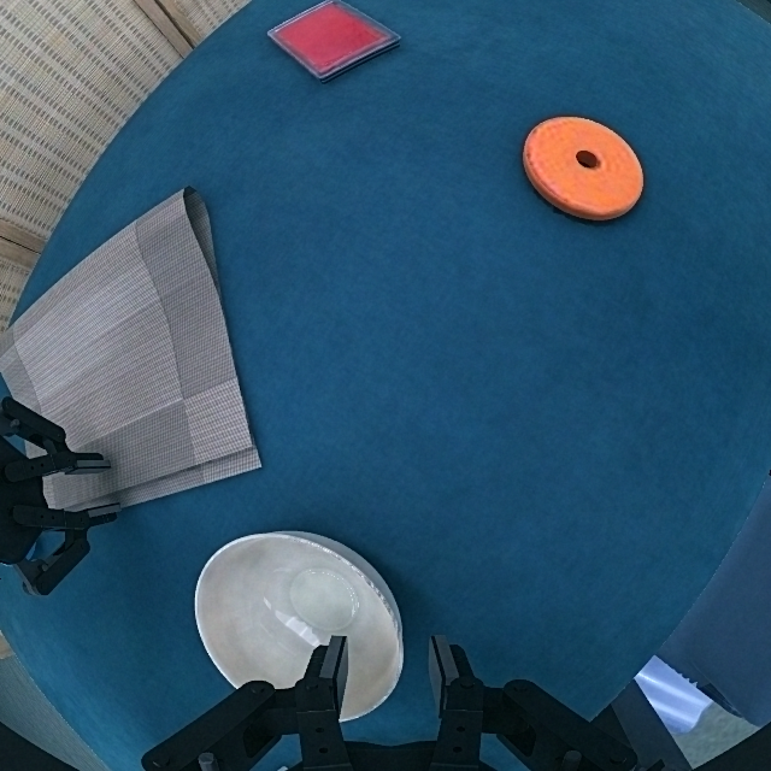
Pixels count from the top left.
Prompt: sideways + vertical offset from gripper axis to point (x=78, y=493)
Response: left: 27.5 centimeters, up: 3.8 centimeters

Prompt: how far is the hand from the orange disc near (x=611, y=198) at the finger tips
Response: ~28.9 centimeters

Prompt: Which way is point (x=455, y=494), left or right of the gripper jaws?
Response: right

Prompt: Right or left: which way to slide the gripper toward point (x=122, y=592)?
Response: left

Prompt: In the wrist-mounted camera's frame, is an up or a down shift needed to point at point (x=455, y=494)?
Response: up

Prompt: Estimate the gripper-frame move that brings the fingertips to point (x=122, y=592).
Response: left: 23.1 centimeters, down: 4.7 centimeters, forward: 11.9 centimeters

